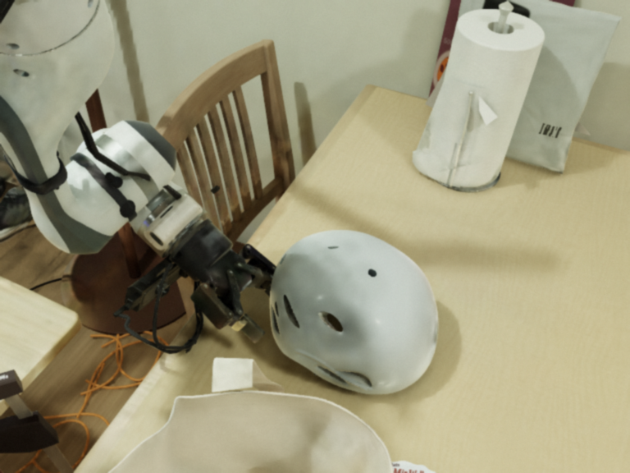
Can you tell how far the wooden chair at pixel (211, 85) is from the camera in meters?
Answer:
1.19 metres
Say the depth of the spot at pixel (54, 277). Answer in meters.
Answer:
1.94 metres
Which of the helmet at pixel (378, 291) and the white paper towel roll at pixel (505, 75) is at the greater distance from the camera?
Answer:
The white paper towel roll
Which is the far one, the spot at pixel (198, 22) or the spot at pixel (375, 375)?
Answer:
The spot at pixel (198, 22)
For the spot at pixel (127, 48) and the spot at pixel (379, 44), which is farther from the camera?
Answer:
The spot at pixel (127, 48)
how far away is the spot at pixel (253, 395) from the camera in this shot
Answer in meters.
Answer:
0.44 metres
So how far away from us is the spot at pixel (353, 75) in this picture in meters?
Answer:
1.39 metres
Distance, the white paper towel roll at pixel (505, 75) to the helmet at pixel (378, 291) in meters?
Answer:
0.44 metres
